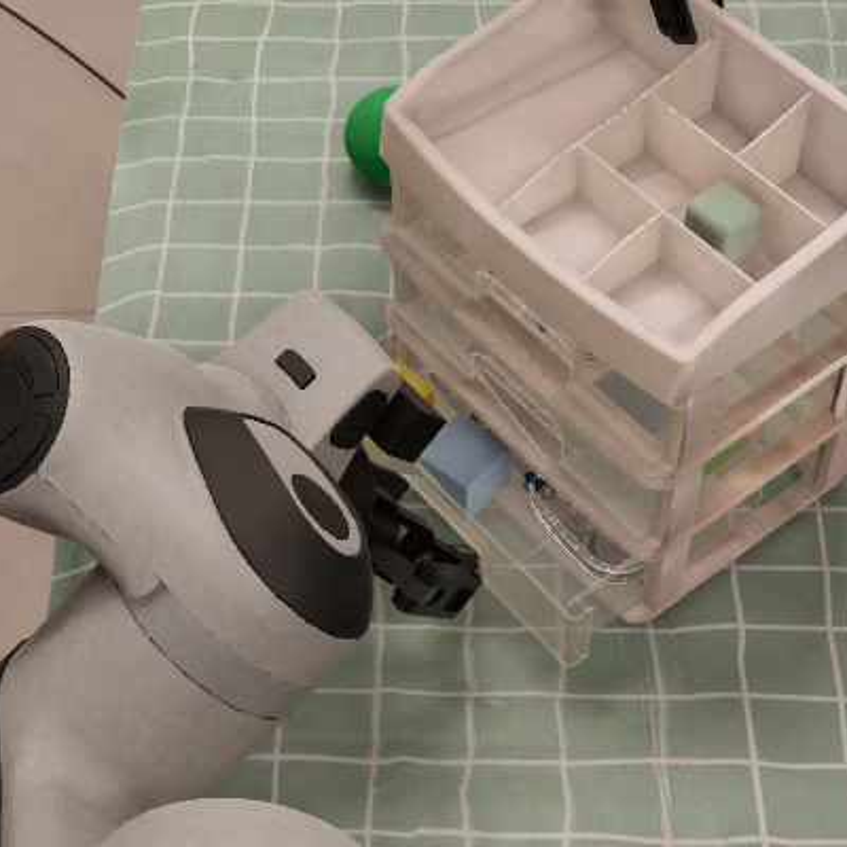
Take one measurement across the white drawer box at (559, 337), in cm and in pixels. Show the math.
Physical size ≈ 28.9 cm
Edge pixels: (406, 478), (834, 87)
Size in pixels = √((834 - 406)² + (478 - 87)²) = 580 px
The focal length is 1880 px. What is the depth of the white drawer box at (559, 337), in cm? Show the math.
Depth = focal length × physical size / size in pixels = 1880 × 28.9 / 580 = 93.7 cm
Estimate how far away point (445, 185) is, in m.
0.892
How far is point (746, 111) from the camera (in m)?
0.918
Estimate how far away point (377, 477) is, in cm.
99.0
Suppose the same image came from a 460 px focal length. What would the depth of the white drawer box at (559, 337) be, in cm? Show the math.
Depth = focal length × physical size / size in pixels = 460 × 28.9 / 580 = 22.9 cm
